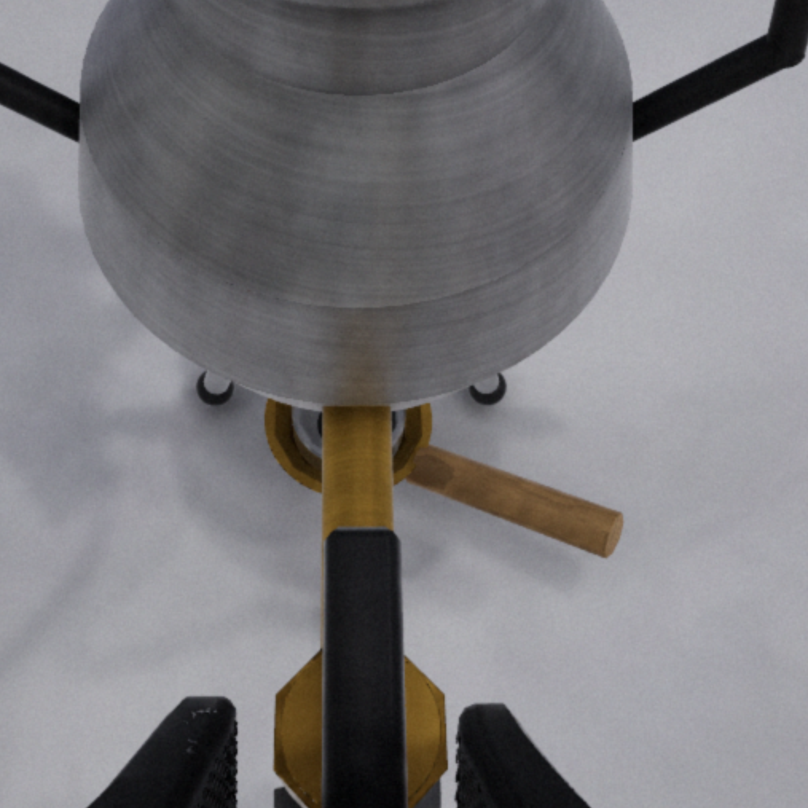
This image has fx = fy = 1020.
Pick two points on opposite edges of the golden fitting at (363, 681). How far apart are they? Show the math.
Real span ≈ 2.0 cm
Edges: (295, 681), (426, 681)
Apparent span = 426 − 295 = 131 px
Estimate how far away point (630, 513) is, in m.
0.356
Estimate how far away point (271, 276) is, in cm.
16.2
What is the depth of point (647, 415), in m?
0.372
